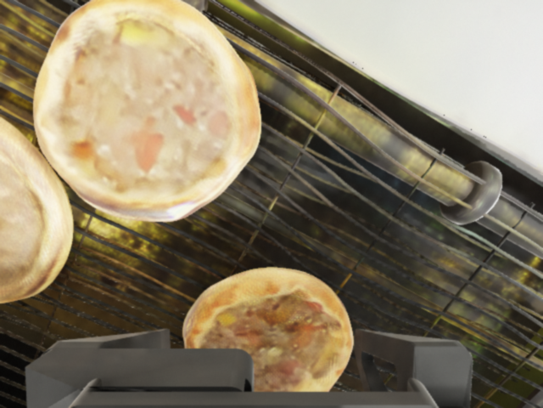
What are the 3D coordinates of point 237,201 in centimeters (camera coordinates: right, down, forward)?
(-1.9, -0.2, 21.6)

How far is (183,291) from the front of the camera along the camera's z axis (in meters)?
0.278

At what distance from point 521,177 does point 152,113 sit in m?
0.249

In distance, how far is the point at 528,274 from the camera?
29.2 cm

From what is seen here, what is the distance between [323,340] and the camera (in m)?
0.225

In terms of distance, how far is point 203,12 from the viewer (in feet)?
0.625

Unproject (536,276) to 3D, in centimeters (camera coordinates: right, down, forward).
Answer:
(20.3, 5.6, 29.3)

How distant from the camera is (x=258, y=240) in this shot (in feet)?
0.886

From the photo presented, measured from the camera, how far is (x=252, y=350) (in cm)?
22.8

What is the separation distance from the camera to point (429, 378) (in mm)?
130

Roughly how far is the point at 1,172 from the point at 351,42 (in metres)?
0.179

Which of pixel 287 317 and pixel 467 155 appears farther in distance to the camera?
pixel 467 155

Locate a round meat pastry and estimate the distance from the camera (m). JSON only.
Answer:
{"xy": [179, 131], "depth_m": 0.185}

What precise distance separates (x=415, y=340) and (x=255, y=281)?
94 millimetres

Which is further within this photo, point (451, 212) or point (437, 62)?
point (451, 212)

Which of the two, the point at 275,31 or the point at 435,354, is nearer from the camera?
the point at 435,354

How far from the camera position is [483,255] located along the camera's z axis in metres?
0.285

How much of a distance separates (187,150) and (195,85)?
31 mm
